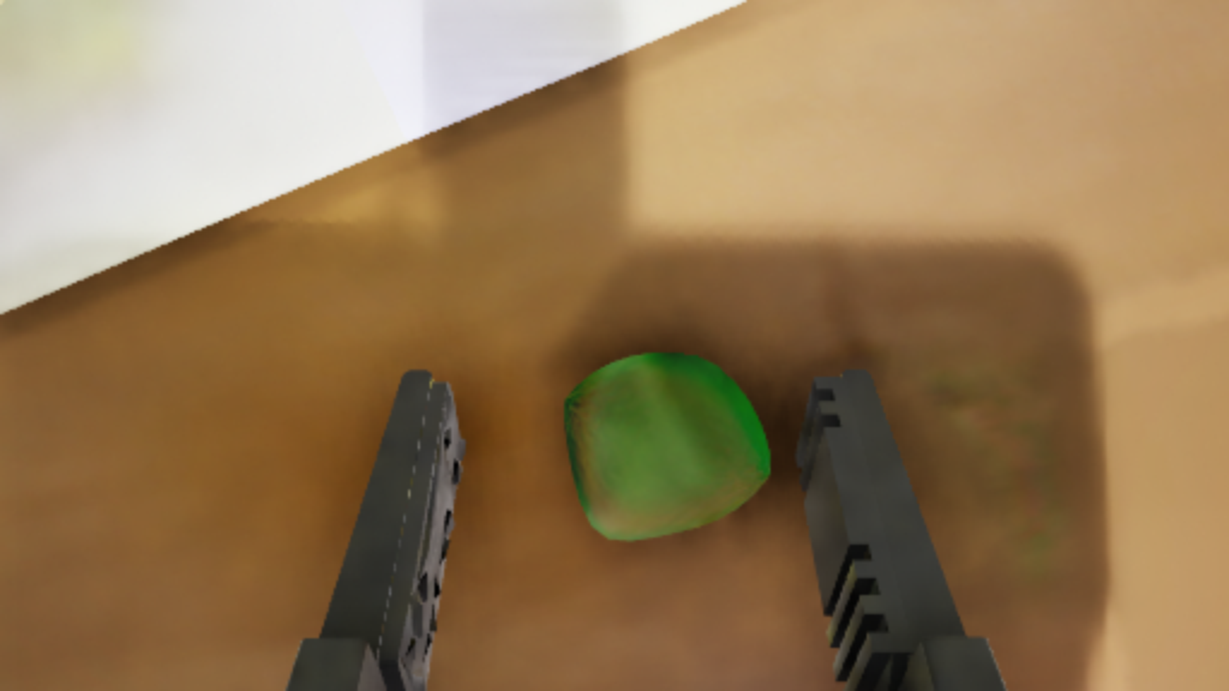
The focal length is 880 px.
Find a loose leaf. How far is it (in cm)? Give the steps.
Position in the image: (668, 433)
Opposite edges: (571, 465), (758, 418)
Size in pixels = √((758 - 571)² + (465 - 418)²) = 193 px
Actual size ≈ 2.8 cm
Distance from the camera = focal length · actual size / size in pixels = 880 · 2.8 / 193 = 12.8 cm
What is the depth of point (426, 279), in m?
0.132
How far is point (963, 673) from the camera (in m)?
0.079
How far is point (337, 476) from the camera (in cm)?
13.2
